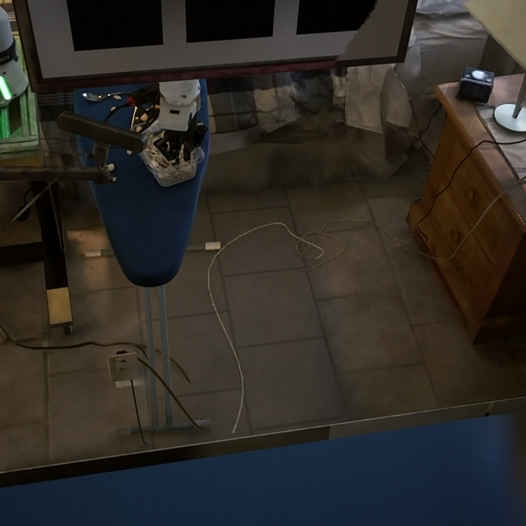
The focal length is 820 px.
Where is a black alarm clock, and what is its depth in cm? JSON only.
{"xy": [480, 82], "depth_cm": 256.2}
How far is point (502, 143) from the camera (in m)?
2.481
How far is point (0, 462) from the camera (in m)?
2.462
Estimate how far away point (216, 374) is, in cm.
269.7
